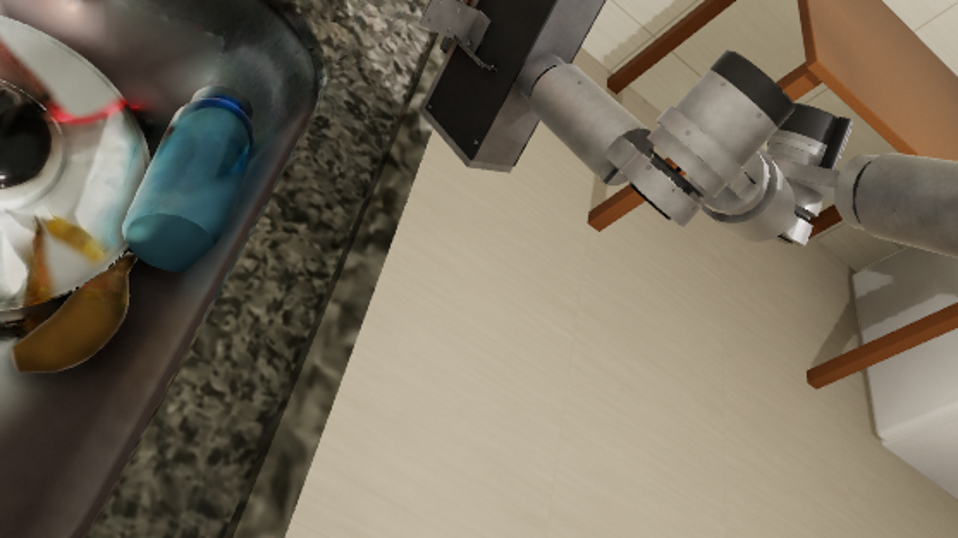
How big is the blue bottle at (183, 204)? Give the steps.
Actual size ≈ 13.5 cm
Edge pixels: (155, 266), (230, 103)
Size in the image = √((230 − 155)² + (266 − 103)²) = 179 px
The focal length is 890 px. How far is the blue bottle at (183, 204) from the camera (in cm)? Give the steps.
Depth = focal length × actual size / size in the image = 890 × 13.5 / 179 = 67.1 cm
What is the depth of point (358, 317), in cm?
57.7
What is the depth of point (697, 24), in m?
2.60
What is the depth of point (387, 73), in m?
0.74
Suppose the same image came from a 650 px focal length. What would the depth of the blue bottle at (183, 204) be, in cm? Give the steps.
Depth = focal length × actual size / size in the image = 650 × 13.5 / 179 = 49.0 cm
